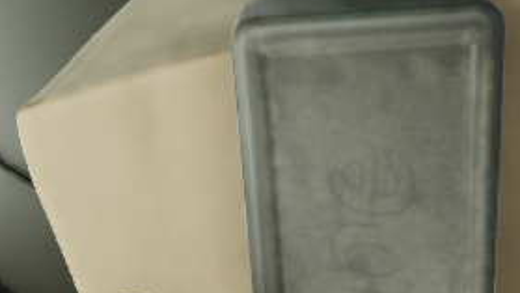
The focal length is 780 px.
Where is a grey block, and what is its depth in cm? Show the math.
Position in the image: (369, 77)
Edges: (244, 200), (499, 200)
Apparent size = 499 − 244 = 255 px
True size ≈ 5.2 cm
Distance = focal length × true size / apparent size = 780 × 5.2 / 255 = 15.9 cm
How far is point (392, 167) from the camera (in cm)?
15.7
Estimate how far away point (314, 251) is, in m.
0.163
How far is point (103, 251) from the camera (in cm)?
19.5
